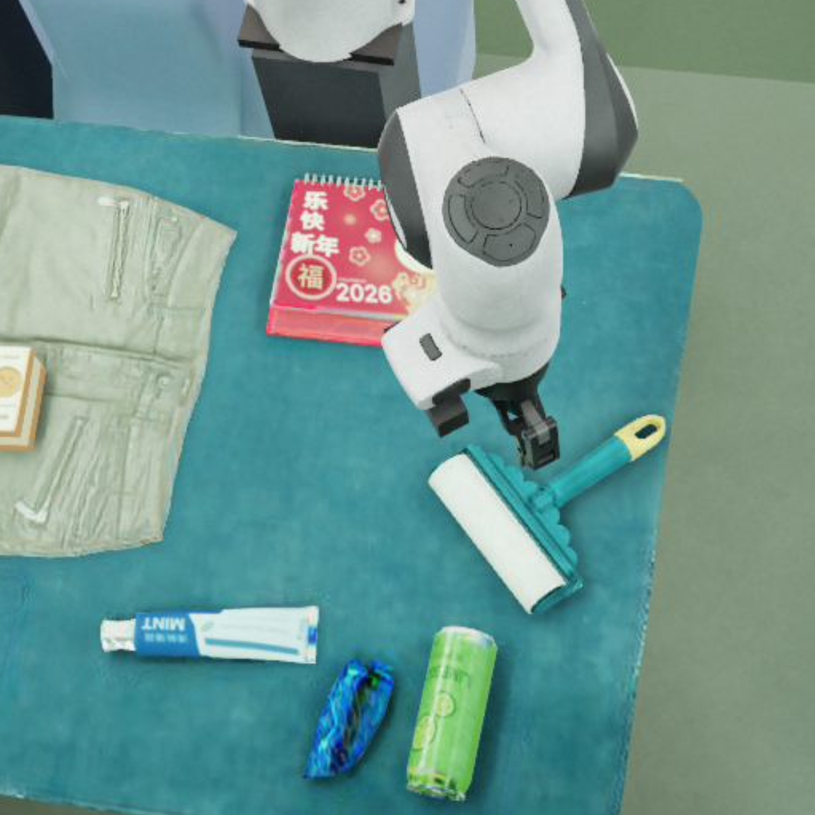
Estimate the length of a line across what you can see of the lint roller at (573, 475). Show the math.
Physical size ≈ 21.3 cm
Edge pixels: (479, 548), (653, 414)
Size in pixels = √((653 − 479)² + (548 − 414)²) = 220 px
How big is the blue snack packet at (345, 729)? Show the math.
Physical size ≈ 11.5 cm
Edge pixels: (327, 776), (374, 660)
Size in pixels = √((374 − 327)² + (776 − 660)²) = 125 px
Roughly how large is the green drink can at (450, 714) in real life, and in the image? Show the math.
Physical size ≈ 15.3 cm
Edge pixels: (434, 797), (468, 628)
Size in pixels = √((468 − 434)² + (797 − 628)²) = 172 px
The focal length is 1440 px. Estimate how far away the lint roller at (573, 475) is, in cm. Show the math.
Depth = focal length × physical size ÷ size in pixels = 1440 × 21.3 ÷ 220 = 139.4 cm
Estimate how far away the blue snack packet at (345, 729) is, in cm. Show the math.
Depth = focal length × physical size ÷ size in pixels = 1440 × 11.5 ÷ 125 = 132.5 cm
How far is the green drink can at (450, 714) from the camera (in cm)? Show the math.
Depth = focal length × physical size ÷ size in pixels = 1440 × 15.3 ÷ 172 = 128.1 cm
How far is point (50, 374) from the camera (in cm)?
144.5
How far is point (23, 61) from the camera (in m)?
1.805
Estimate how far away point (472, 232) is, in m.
0.913
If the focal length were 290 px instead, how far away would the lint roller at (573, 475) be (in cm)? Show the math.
Depth = focal length × physical size ÷ size in pixels = 290 × 21.3 ÷ 220 = 28.1 cm
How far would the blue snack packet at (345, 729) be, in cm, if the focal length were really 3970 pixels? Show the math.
Depth = focal length × physical size ÷ size in pixels = 3970 × 11.5 ÷ 125 = 365.2 cm
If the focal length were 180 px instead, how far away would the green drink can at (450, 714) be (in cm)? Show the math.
Depth = focal length × physical size ÷ size in pixels = 180 × 15.3 ÷ 172 = 16.0 cm
